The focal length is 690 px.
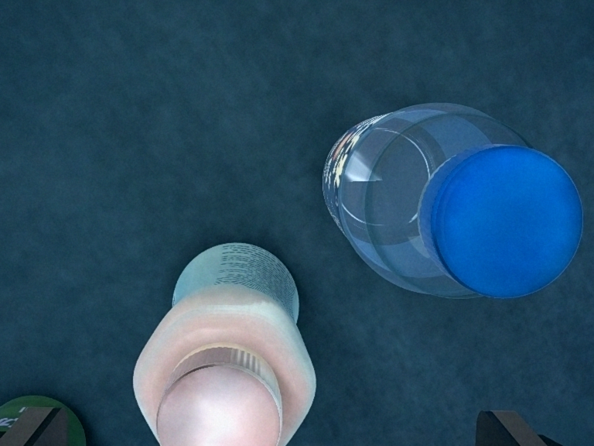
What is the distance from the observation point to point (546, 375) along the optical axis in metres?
0.397

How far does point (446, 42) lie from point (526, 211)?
0.221m

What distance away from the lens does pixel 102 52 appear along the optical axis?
36.5cm

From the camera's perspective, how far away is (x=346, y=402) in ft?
1.290

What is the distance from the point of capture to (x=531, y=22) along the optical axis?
373 millimetres

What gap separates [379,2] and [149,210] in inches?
6.60

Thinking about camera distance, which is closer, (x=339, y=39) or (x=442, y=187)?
(x=442, y=187)

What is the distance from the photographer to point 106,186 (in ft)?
1.224

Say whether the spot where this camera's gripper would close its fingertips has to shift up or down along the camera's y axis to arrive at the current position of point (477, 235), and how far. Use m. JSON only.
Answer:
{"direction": "up", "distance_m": 0.044}

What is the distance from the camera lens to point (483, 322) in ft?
1.284

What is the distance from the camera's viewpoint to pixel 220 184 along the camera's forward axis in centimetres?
37.6

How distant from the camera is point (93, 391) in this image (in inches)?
15.19

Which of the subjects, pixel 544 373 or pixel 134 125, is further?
pixel 544 373

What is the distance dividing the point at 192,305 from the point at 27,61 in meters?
0.197

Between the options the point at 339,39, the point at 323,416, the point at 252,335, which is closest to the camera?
the point at 252,335

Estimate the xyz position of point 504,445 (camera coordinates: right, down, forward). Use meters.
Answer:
(0.039, 0.042, 0.129)

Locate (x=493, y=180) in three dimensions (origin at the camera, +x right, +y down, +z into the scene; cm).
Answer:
(4.9, -1.1, 17.3)

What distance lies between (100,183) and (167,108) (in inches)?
2.15

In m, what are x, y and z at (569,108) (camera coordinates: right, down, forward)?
(0.151, -0.063, 0.379)

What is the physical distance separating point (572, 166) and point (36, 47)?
11.76 inches

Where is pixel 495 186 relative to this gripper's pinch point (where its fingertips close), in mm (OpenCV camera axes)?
(55, -57, 23)

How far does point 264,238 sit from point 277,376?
150 mm

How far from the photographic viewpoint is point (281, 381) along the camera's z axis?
23.8cm

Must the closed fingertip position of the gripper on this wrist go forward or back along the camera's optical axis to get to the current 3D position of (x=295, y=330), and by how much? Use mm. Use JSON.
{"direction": "forward", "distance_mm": 105}

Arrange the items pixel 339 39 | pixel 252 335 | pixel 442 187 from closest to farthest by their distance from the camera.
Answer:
pixel 442 187 < pixel 252 335 < pixel 339 39

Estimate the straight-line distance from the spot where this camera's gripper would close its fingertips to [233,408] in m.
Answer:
0.066
